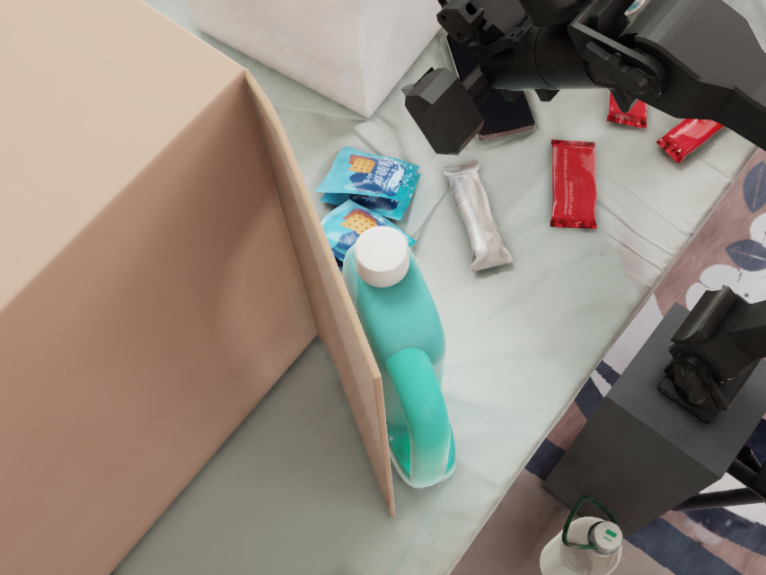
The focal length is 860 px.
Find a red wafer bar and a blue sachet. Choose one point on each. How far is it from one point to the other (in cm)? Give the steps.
Red wafer bar: pixel (569, 201), depth ≈ 100.9 cm
Blue sachet: pixel (372, 171), depth ≈ 100.7 cm
Gap across the image ≈ 23.4 cm
Depth gap = 100.9 − 100.7 = 0.2 cm
Total distance = √(gap across the image² + depth gap²) = √(23.4² + 0.2²) = 23.4 cm
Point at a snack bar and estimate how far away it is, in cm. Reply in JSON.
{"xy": [466, 193], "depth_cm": 100.9}
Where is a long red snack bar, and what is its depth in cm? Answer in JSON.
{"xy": [676, 138], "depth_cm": 102.5}
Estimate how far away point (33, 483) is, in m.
0.631
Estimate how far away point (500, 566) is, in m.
1.341
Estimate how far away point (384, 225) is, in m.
0.992
